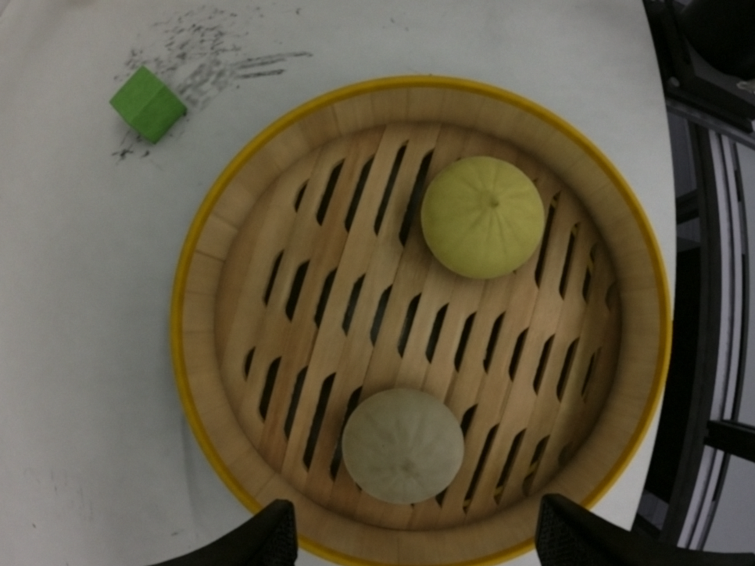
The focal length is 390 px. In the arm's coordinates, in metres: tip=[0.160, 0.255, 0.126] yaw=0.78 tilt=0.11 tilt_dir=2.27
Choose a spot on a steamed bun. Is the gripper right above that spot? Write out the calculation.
Steamed bun: at (414, 460)
Spot straight below the gripper: (413, 483)
Gap right in the image ~ -0.001 m
Gap up in the image ~ 0.011 m
Image right, in the arm's axes = (cos(yaw), sin(yaw)) = (cos(0.78), sin(0.78)) = (0.711, 0.703)
Image up, in the arm's axes = (-sin(yaw), cos(yaw)) = (-0.703, 0.711)
Move = gap right * image right + gap up * image up = -0.001 * (0.711, 0.703) + 0.011 * (-0.703, 0.711) = (-0.008, 0.007) m
Target = tip + move = (0.160, 0.255) + (-0.008, 0.007) = (0.152, 0.262) m
Length of the move = sqrt((-0.008)**2 + 0.007**2) = 0.011 m
Lined up (within 0.02 m)? 0.011 < 0.02, so yes
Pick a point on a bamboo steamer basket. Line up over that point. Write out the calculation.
Bamboo steamer basket: at (237, 278)
Spot straight below the gripper: (413, 483)
Gap right in the image ~ -0.085 m
Gap up in the image ~ 0.084 m
Image right, in the arm's axes = (cos(yaw), sin(yaw)) = (cos(0.78), sin(0.78)) = (0.711, 0.703)
Image up, in the arm's axes = (-sin(yaw), cos(yaw)) = (-0.703, 0.711)
Move = gap right * image right + gap up * image up = -0.085 * (0.711, 0.703) + 0.084 * (-0.703, 0.711) = (-0.119, 0.000) m
Target = tip + move = (0.160, 0.255) + (-0.119, 0.000) = (0.041, 0.255) m
Length of the move = sqrt((-0.119)**2 + 0.000**2) = 0.119 m
Lined up before the move (within 0.02 m)? 0.119 >= 0.02, so no
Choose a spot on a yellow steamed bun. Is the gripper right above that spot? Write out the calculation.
Yellow steamed bun: at (488, 225)
Spot straight below the gripper: (413, 483)
Gap right in the image ~ 0.029 m
Gap up in the image ~ 0.099 m
Image right, in the arm's axes = (cos(yaw), sin(yaw)) = (cos(0.78), sin(0.78)) = (0.711, 0.703)
Image up, in the arm's axes = (-sin(yaw), cos(yaw)) = (-0.703, 0.711)
Move = gap right * image right + gap up * image up = 0.029 * (0.711, 0.703) + 0.099 * (-0.703, 0.711) = (-0.049, 0.091) m
Target = tip + move = (0.160, 0.255) + (-0.049, 0.091) = (0.111, 0.346) m
Length of the move = sqrt((-0.049)**2 + 0.091**2) = 0.103 m
Lined up (within 0.02 m)? 0.103 >= 0.02, so no
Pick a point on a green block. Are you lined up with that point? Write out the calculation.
Green block: at (151, 114)
Spot straight below the gripper: (413, 483)
Gap right in the image ~ -0.159 m
Gap up in the image ~ 0.189 m
Image right, in the arm's axes = (cos(yaw), sin(yaw)) = (cos(0.78), sin(0.78)) = (0.711, 0.703)
Image up, in the arm's axes = (-sin(yaw), cos(yaw)) = (-0.703, 0.711)
Move = gap right * image right + gap up * image up = -0.159 * (0.711, 0.703) + 0.189 * (-0.703, 0.711) = (-0.246, 0.023) m
Target = tip + move = (0.160, 0.255) + (-0.246, 0.023) = (-0.086, 0.278) m
Length of the move = sqrt((-0.246)**2 + 0.023**2) = 0.247 m
Lined up (within 0.02 m)? 0.247 >= 0.02, so no
